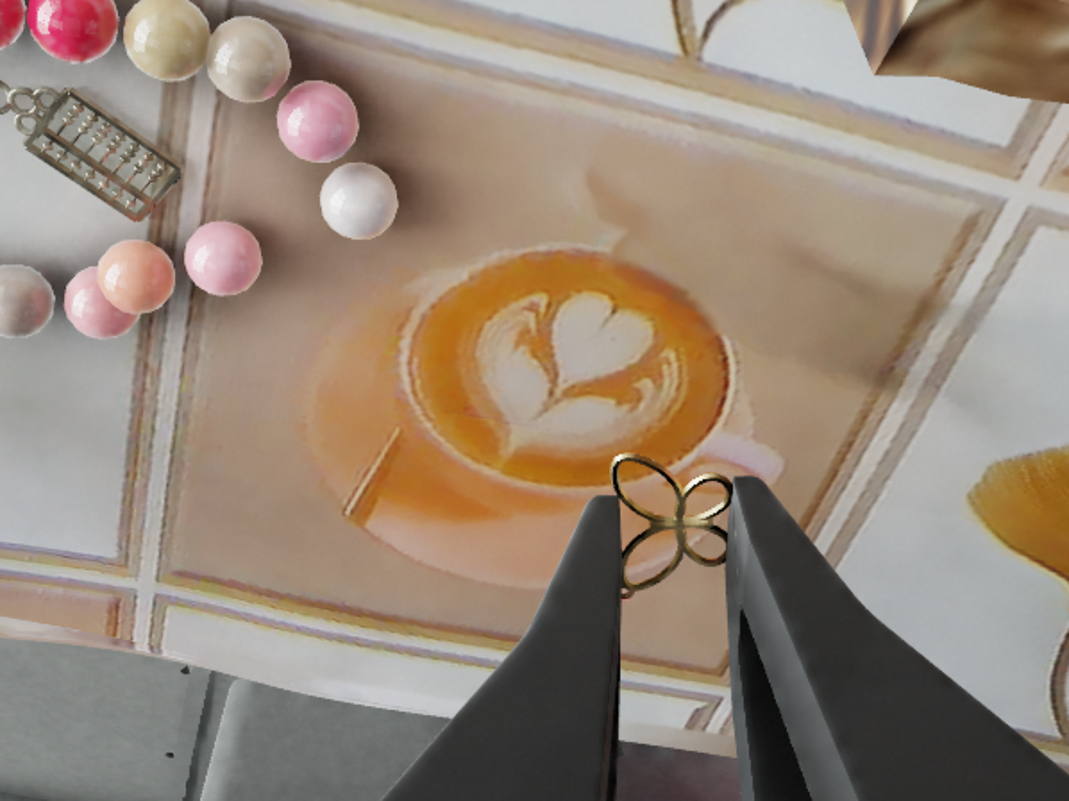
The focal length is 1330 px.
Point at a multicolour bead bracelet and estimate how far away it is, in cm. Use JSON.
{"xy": [156, 43], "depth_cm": 14.3}
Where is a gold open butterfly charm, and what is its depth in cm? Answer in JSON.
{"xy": [653, 519], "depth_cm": 14.7}
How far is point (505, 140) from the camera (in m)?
0.163
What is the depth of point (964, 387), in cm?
18.9
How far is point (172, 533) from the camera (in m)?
0.204
